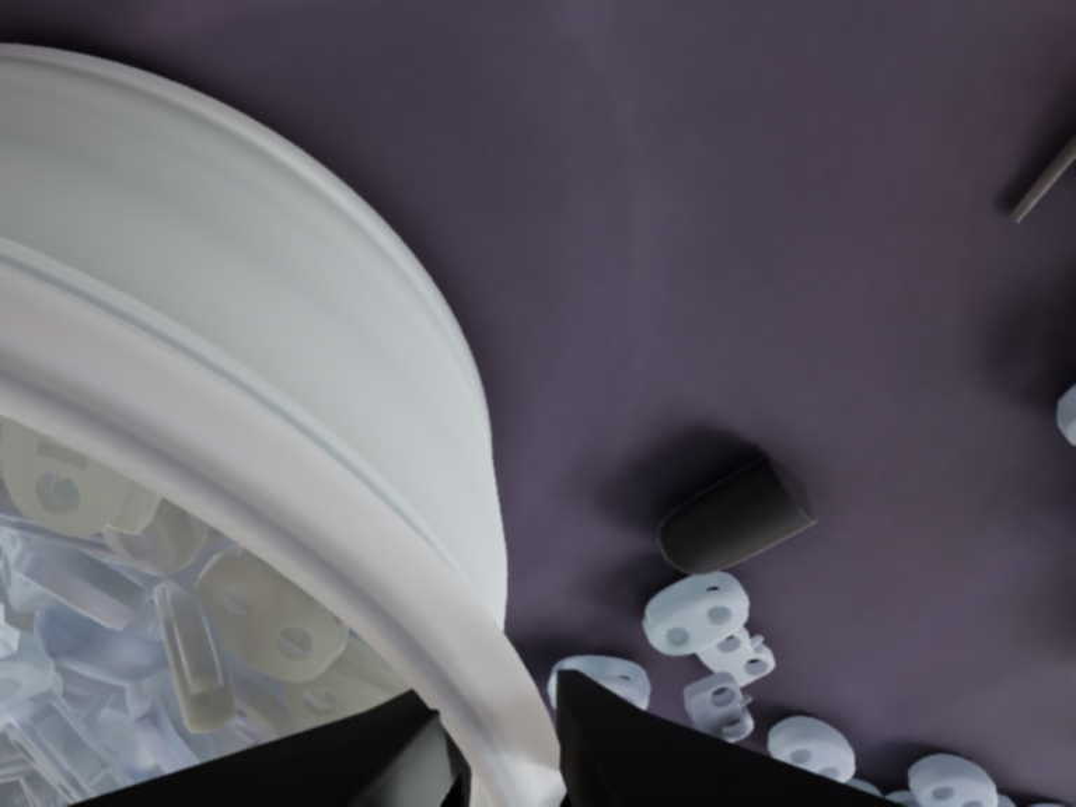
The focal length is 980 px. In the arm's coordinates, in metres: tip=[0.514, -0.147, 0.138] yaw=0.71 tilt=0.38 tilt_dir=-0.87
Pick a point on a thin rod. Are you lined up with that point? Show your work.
Thin rod: pixel (1033, 194)
Going straight down, the gripper lands at: (521, 422)
Offset right in the image ≈ 0.080 m
Offset up in the image ≈ 0.046 m
Image right, in the arm's axes = (cos(yaw), sin(yaw)) = (cos(0.71), sin(0.71)) = (0.758, 0.652)
Image up, in the arm's axes = (-sin(yaw), cos(yaw)) = (-0.652, 0.758)
Move = offset right · image right + offset up · image up = 0.080 · (0.758, 0.652) + 0.046 · (-0.652, 0.758) = (0.031, 0.087) m
New position = tip + move = (0.514, -0.147) + (0.031, 0.087) = (0.545, -0.060) m
Distance to move = √(0.031² + 0.087²) = 0.092 m
Lined up (within 0.02 m)? 0.092 ≥ 0.02, so no
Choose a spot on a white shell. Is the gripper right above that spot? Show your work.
White shell: pixel (684, 622)
Going straight down, the gripper lands at: (521, 422)
Offset right in the image ≈ 0.033 m
Offset up in the image ≈ -0.044 m
Image right, in the arm's axes = (cos(yaw), sin(yaw)) = (cos(0.71), sin(0.71)) = (0.758, 0.652)
Image up, in the arm's axes = (-sin(yaw), cos(yaw)) = (-0.652, 0.758)
Move = offset right · image right + offset up · image up = 0.033 · (0.758, 0.652) + (-0.044) · (-0.652, 0.758) = (0.054, -0.012) m
New position = tip + move = (0.514, -0.147) + (0.054, -0.012) = (0.568, -0.159) m
Distance to move = √(0.054² + (-0.012)²) = 0.055 m
Lined up (within 0.02 m)? 0.055 ≥ 0.02, so no
